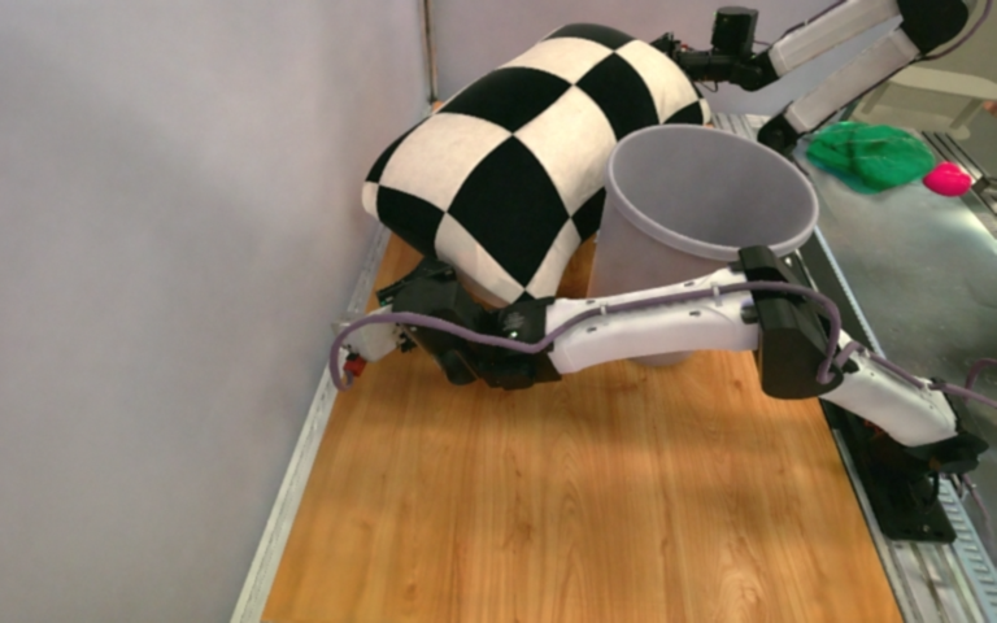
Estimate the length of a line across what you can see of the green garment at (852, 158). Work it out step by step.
True size ≈ 28.4 cm
Endpoints: (807, 158), (934, 158)
Size in the image = 934 − 807 = 127 px
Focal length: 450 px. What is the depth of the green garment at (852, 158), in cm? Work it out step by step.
Distance = focal length × true size ÷ size in the image = 450 × 28.4 ÷ 127 = 100.6 cm
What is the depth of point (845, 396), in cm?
45.0
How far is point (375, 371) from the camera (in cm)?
67.1
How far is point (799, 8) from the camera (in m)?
0.996
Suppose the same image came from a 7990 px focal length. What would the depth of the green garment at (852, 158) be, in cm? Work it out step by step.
Distance = focal length × true size ÷ size in the image = 7990 × 28.4 ÷ 127 = 1786.7 cm
